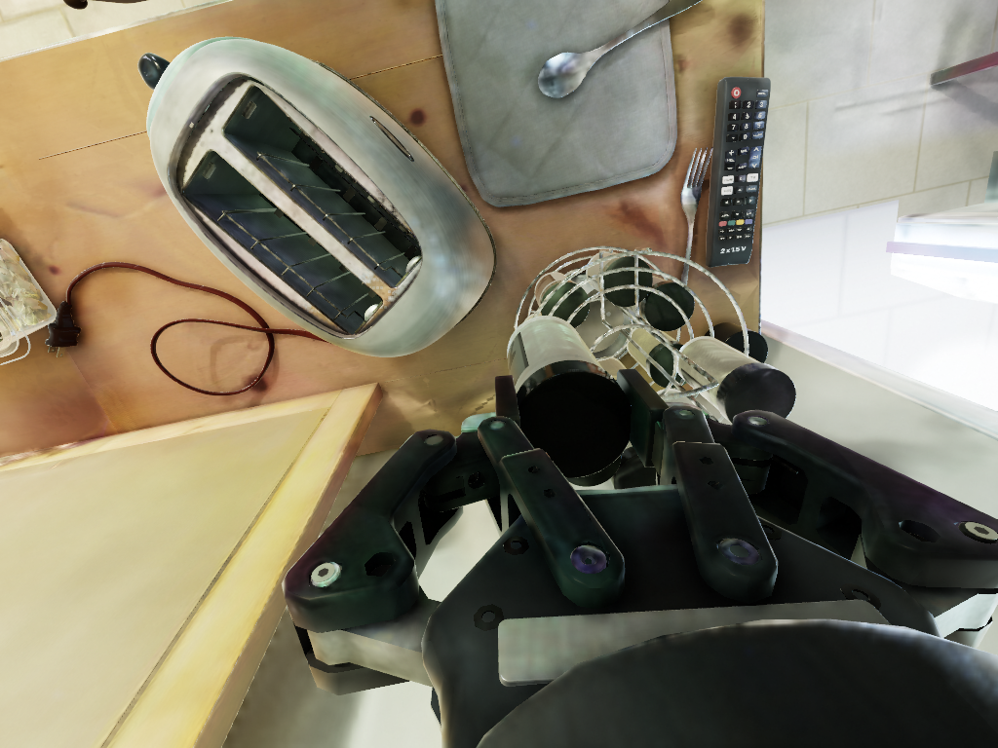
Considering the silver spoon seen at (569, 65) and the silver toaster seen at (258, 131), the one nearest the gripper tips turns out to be the silver toaster.
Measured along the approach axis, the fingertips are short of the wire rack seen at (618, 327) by 15.2 cm.
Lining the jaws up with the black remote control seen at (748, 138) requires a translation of 22.0 cm to the right and 12.5 cm up.
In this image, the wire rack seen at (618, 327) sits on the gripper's right.
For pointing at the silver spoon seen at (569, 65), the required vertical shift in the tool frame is up.
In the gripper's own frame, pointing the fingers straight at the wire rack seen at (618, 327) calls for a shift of 6.7 cm to the right and 1.8 cm down.
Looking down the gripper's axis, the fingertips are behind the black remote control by 30.5 cm.
